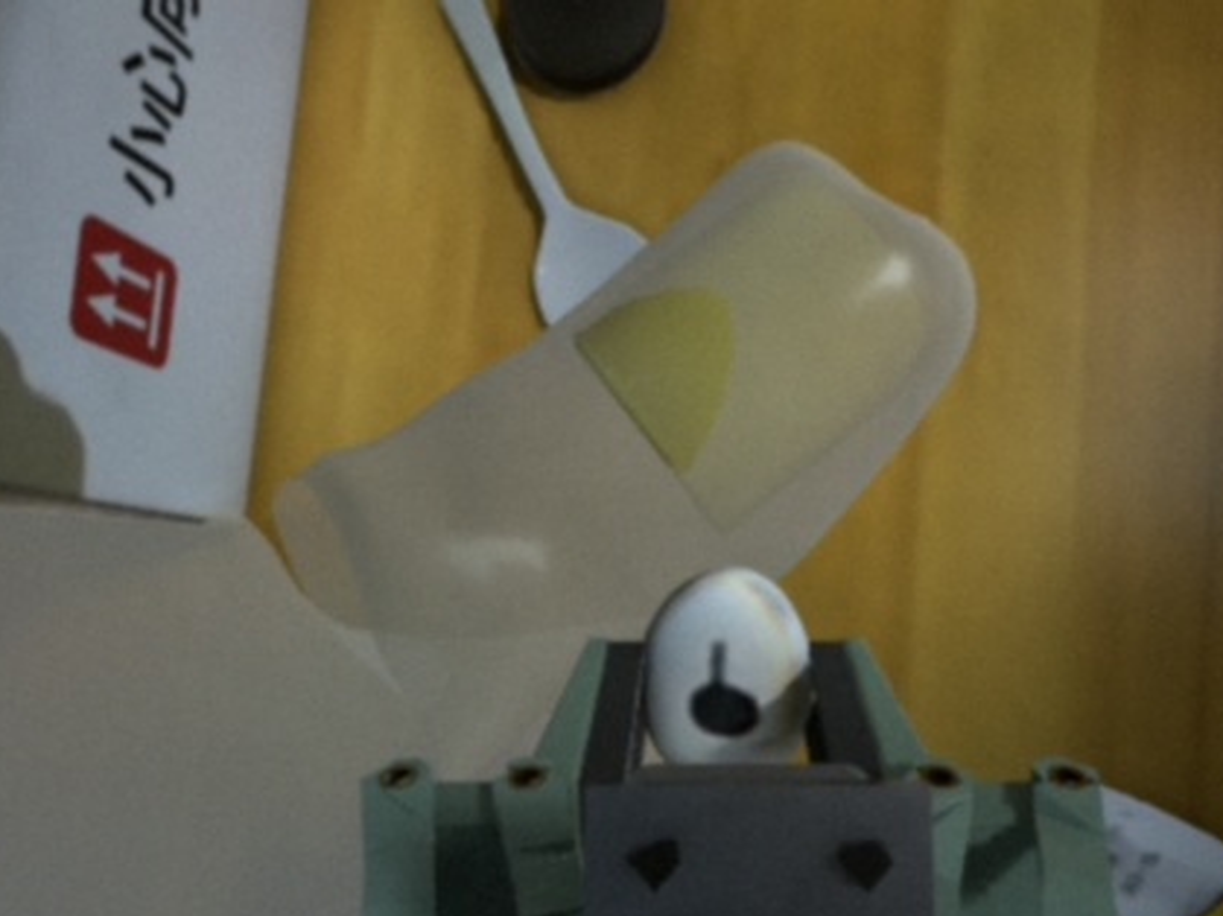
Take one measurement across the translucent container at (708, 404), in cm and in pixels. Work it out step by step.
Physical size ≈ 19.3 cm
Endpoints: (374, 640), (948, 236)
Size in pixels = √((948 - 374)² + (640 - 236)²) = 702 px
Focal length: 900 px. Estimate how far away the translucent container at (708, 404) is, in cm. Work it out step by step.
Distance from the camera = focal length × physical size / size in pixels = 900 × 19.3 / 702 = 24.7 cm
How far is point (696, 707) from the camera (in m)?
0.19
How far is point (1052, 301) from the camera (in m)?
0.31
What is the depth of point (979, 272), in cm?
31.2
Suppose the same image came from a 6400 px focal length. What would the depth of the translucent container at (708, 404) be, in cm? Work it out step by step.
Distance from the camera = focal length × physical size / size in pixels = 6400 × 19.3 / 702 = 176.0 cm
